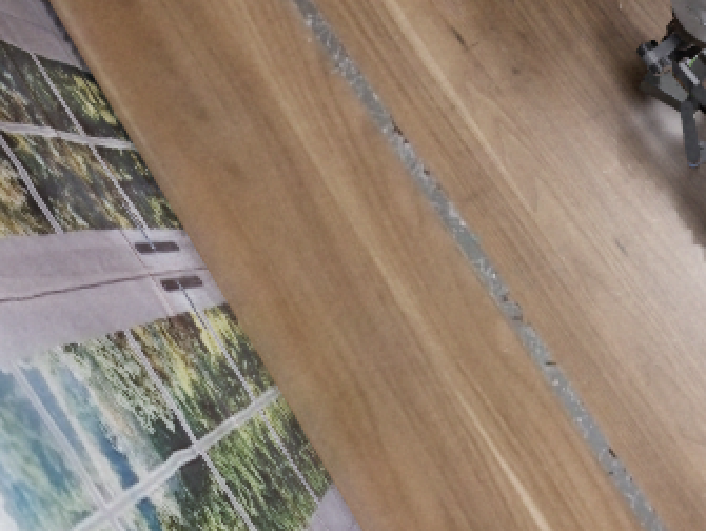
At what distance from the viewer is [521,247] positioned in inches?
44.01

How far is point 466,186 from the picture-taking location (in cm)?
112.8

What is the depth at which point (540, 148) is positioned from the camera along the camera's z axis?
3.650ft

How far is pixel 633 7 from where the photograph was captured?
1.092 metres

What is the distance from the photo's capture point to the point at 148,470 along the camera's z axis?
0.770 meters

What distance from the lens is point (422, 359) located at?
1.140 meters

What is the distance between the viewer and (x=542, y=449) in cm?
111.7

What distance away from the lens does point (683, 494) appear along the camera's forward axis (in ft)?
3.576

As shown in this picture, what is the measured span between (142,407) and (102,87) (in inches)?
20.19

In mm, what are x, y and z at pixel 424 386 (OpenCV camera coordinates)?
(79, 130, 1139)

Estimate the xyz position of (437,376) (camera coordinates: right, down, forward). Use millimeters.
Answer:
(93, 119, 1137)

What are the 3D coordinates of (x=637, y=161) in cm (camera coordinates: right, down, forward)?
(30.7, -11.2, 109.4)

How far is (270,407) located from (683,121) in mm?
518

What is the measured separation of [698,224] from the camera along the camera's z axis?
3.552 feet
